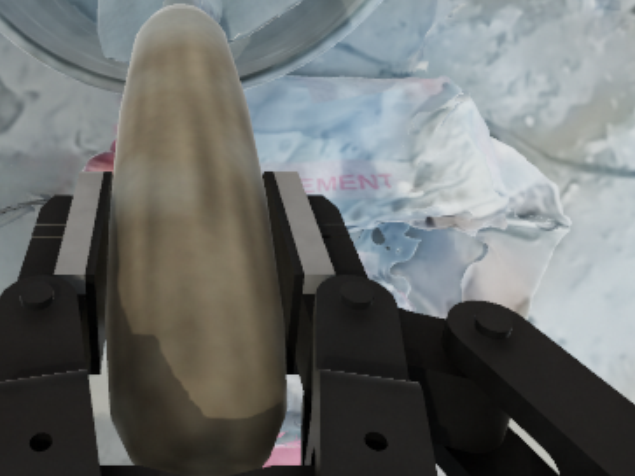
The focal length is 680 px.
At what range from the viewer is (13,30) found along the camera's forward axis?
1.189 feet

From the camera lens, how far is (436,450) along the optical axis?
11.7 centimetres

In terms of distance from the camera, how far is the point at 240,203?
12.4 centimetres

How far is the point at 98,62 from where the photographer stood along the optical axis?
1.387 ft

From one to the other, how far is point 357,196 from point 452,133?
0.354 feet

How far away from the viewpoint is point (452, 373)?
10.7cm

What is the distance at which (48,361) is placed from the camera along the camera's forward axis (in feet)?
0.294

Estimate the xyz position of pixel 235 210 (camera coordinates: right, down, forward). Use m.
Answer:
(-0.016, -0.005, 0.122)

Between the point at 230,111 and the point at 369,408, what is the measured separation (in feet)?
0.246

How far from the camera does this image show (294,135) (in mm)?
713

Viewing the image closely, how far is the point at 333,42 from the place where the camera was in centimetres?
40.4

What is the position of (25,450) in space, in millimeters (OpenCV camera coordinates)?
(-32, 23, 73)

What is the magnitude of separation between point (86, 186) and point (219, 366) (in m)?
0.048

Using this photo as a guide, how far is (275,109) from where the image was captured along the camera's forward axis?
73.4 centimetres

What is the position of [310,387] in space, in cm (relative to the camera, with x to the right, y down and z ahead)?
(-0.3, 2.3, 11.6)
